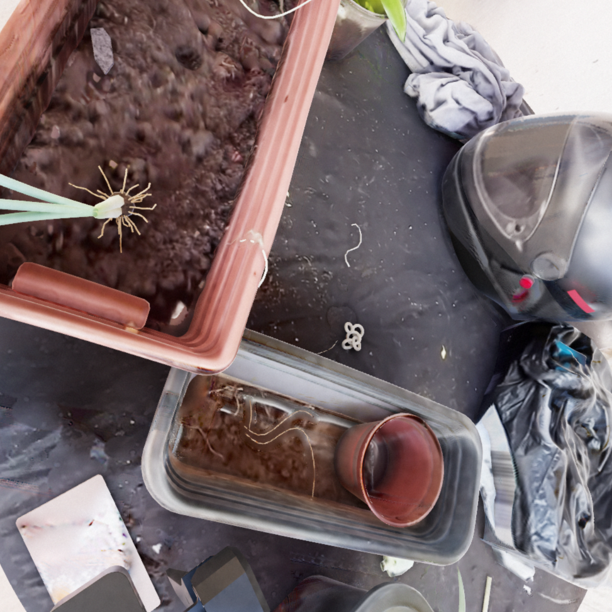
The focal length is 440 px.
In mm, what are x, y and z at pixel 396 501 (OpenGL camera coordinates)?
(93, -201, -457)

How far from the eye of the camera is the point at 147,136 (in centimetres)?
35.9

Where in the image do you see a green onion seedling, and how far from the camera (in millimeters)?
(123, 206), 320 millimeters

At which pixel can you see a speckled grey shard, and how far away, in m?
(105, 47), 0.349 m

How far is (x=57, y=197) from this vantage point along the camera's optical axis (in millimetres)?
241

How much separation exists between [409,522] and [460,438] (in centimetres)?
10.5

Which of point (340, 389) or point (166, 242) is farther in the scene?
point (340, 389)

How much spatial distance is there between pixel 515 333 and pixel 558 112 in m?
0.285

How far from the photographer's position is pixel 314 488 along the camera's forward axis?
18.08 inches

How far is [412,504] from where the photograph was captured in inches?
17.56

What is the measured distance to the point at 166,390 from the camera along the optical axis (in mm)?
329

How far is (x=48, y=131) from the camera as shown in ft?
1.077

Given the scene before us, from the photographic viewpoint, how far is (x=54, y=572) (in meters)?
0.356

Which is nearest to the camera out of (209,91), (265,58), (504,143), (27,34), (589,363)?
(27,34)

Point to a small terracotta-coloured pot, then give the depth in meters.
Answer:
[407, 483], 0.471 meters

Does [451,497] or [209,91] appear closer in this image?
[209,91]

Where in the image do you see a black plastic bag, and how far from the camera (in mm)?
(575, 513), 515 mm

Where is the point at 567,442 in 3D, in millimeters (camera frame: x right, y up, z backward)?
(319, -167, -541)

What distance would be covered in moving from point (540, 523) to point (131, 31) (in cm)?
63.5

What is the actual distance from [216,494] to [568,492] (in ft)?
1.341

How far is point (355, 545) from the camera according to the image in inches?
14.75
